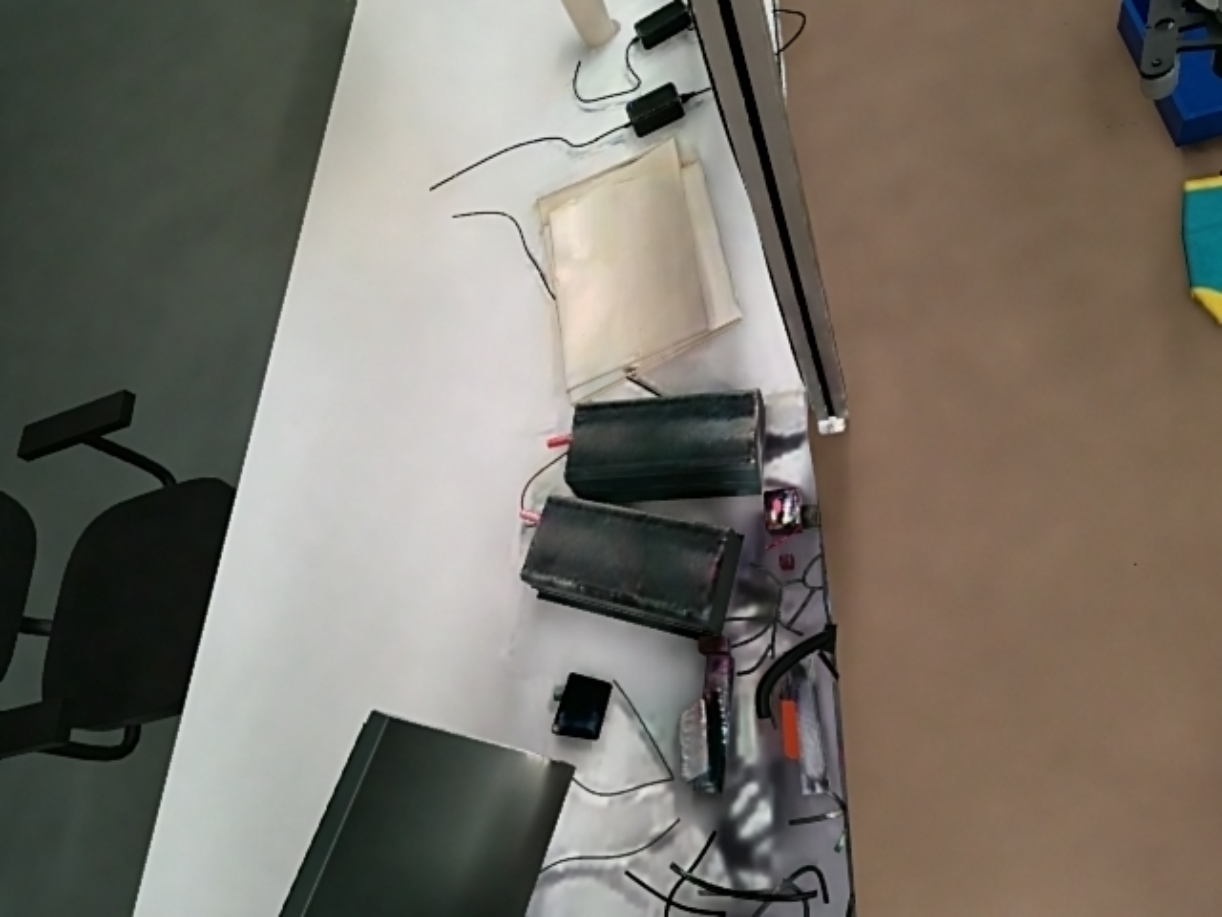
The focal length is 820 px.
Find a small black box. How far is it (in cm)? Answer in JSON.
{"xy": [585, 702], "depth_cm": 94.8}
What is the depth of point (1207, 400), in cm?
85.4
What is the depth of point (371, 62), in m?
1.703
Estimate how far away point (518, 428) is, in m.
1.169
